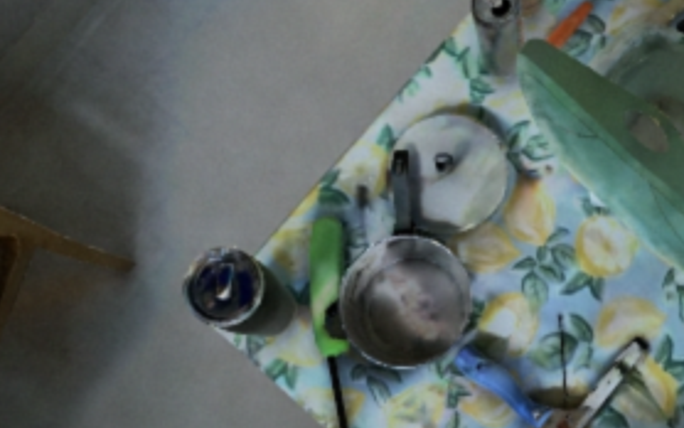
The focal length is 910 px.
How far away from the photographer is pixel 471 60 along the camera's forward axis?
1200 mm

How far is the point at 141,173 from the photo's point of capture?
2.13m

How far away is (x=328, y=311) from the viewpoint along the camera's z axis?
113.7 centimetres

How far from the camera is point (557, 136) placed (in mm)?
785

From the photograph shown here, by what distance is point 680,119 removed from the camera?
103.6 cm

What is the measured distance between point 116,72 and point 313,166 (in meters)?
0.53

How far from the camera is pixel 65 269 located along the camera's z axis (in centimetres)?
211.6

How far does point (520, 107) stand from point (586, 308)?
275 millimetres

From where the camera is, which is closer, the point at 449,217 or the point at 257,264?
the point at 257,264

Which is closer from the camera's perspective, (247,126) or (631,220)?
(631,220)

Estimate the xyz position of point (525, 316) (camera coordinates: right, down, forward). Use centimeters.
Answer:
(22.3, 12.4, 109.2)

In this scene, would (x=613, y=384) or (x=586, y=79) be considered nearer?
(x=586, y=79)

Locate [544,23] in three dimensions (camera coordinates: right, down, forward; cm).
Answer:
(26.5, -24.7, 119.0)

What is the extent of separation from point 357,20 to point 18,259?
0.89 meters

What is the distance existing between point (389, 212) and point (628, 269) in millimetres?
307

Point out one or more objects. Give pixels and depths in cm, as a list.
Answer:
- saucepan (412, 289): 113.3 cm

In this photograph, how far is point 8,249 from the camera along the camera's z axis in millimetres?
1659

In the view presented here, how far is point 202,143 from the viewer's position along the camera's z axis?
211.9 centimetres
